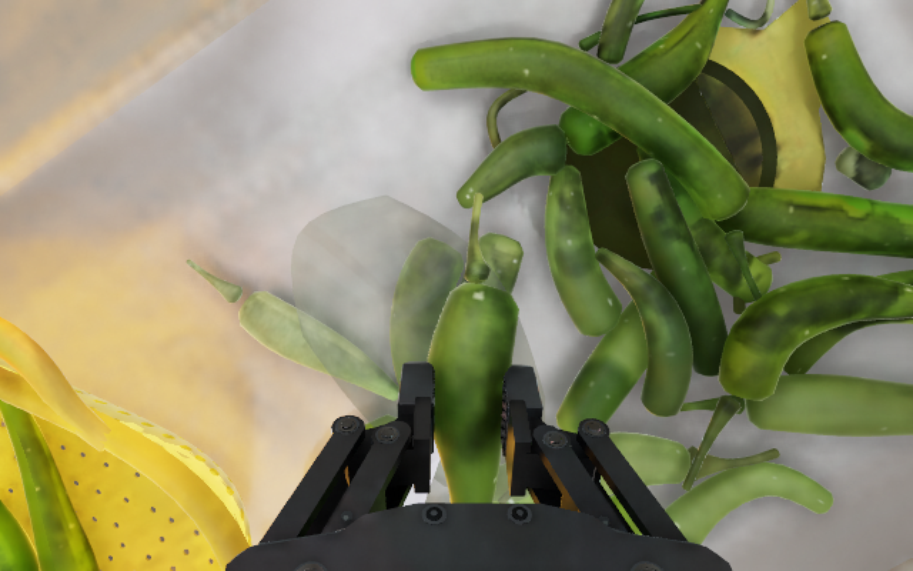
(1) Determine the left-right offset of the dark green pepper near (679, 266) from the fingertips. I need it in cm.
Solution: 7.7 cm right
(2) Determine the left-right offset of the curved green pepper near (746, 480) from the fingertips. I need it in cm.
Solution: 11.0 cm right
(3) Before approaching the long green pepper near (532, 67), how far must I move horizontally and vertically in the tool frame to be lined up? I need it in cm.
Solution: 2.5 cm right, 6.3 cm up
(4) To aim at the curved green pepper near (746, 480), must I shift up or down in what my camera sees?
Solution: down
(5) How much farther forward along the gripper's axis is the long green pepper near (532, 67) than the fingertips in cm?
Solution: 9.1 cm
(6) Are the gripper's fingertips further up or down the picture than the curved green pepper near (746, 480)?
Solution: up
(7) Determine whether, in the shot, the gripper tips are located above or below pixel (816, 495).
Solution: above
